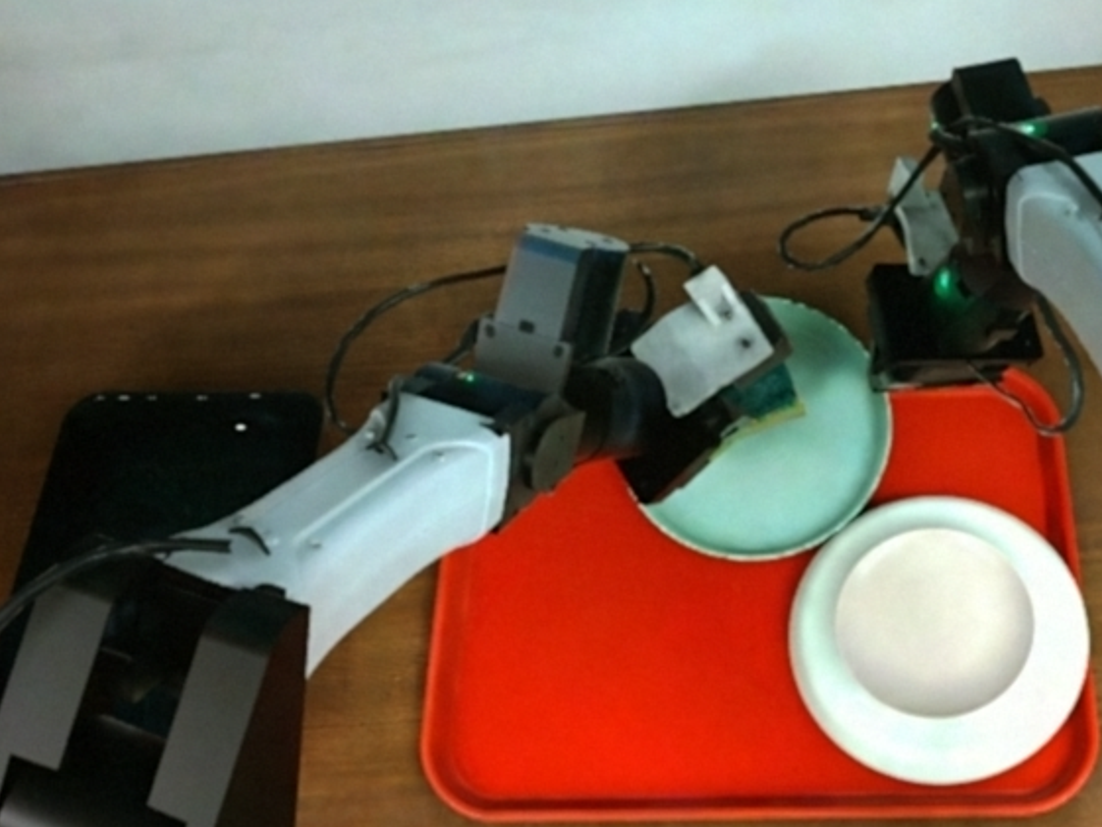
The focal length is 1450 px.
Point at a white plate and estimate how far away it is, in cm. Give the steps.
Location: (963, 694)
Endpoints: (790, 640), (1088, 640)
Span in the image = 1088 - 790 = 298 px
Physical span ≈ 18.1 cm
Distance = focal length · physical span / span in the image = 1450 · 18.1 / 298 = 88.1 cm
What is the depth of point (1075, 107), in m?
1.133
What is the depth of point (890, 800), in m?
0.856
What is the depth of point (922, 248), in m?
0.868
